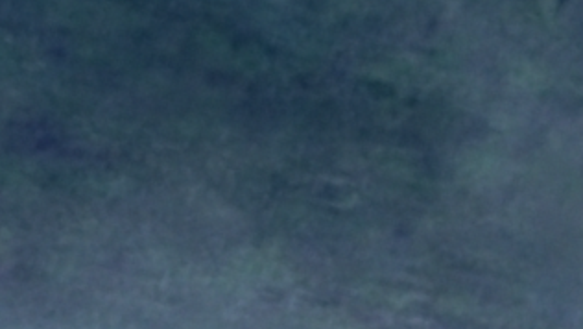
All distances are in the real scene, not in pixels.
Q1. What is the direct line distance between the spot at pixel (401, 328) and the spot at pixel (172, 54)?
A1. 58 mm

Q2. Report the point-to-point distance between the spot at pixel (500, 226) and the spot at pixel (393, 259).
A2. 18 mm

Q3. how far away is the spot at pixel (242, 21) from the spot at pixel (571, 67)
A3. 51 mm

